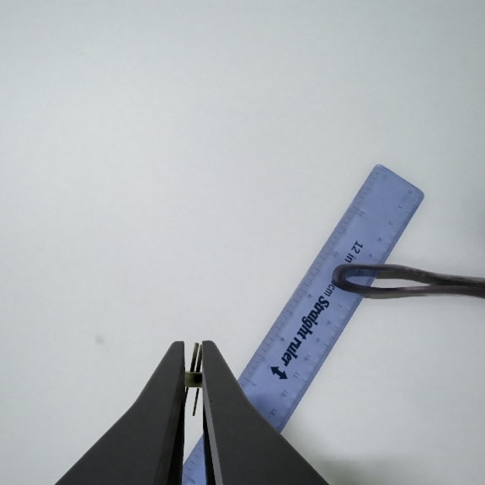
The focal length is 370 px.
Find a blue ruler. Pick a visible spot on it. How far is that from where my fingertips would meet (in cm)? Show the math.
Where the fingertips would meet: at (193, 357), depth ≈ 10.6 cm
Blue ruler: at (376, 238), depth ≈ 19.1 cm
Forward = object depth - fingertip depth = 19.1 - 10.6 = 8.5 cm
Right of the fingertips ≈ 9.1 cm
Down from the fingertips ≈ -3.5 cm
Total distance = √(forward² + right² + down²) = √(8.5² + 9.1² + (-3.5)²) = 12.9 cm
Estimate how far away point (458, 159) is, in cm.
20.2
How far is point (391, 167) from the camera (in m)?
0.20
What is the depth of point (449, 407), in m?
0.18
